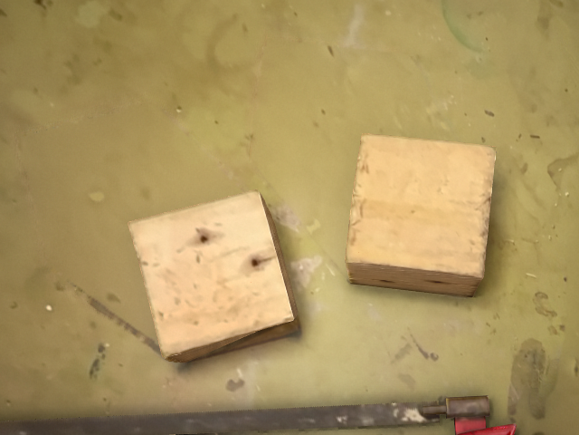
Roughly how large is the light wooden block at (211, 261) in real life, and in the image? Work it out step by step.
Real size ≈ 8.3 cm
Endpoints: (196, 204), (232, 342)
Apparent size = √((232 − 196)² + (342 − 204)²) = 143 px
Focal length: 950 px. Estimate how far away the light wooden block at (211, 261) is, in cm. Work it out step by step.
Depth = focal length × real size / apparent size = 950 × 8.3 / 143 = 55.1 cm
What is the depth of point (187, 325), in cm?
54.2
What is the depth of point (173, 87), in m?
0.662
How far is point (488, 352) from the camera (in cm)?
60.3
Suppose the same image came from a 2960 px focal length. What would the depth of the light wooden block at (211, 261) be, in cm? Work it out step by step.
Depth = focal length × real size / apparent size = 2960 × 8.3 / 143 = 171.8 cm
